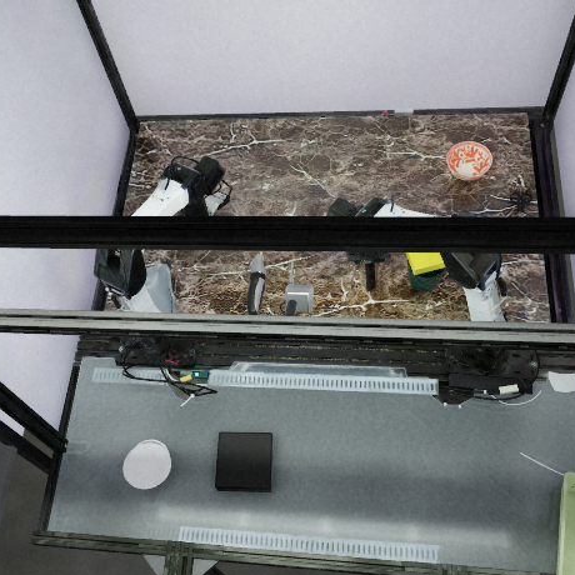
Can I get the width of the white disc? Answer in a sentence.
I'd say 0.11 m.
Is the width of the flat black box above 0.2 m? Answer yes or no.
No
